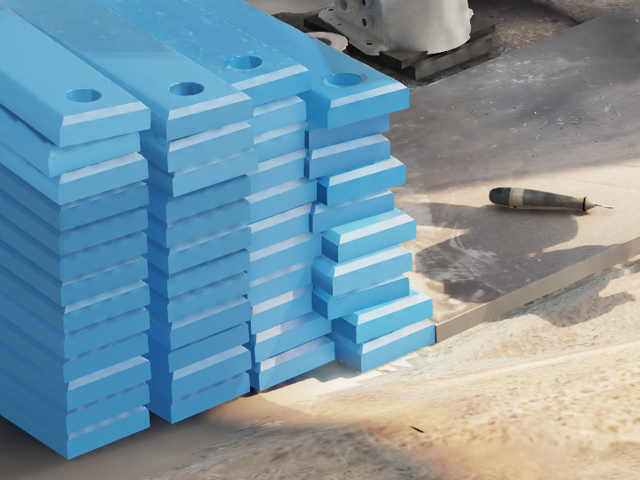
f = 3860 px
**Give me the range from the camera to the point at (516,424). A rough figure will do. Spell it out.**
Four hundred fourteen centimetres.

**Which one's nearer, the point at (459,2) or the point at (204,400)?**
The point at (204,400).

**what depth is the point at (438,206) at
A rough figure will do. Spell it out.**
Four hundred seventy-eight centimetres.

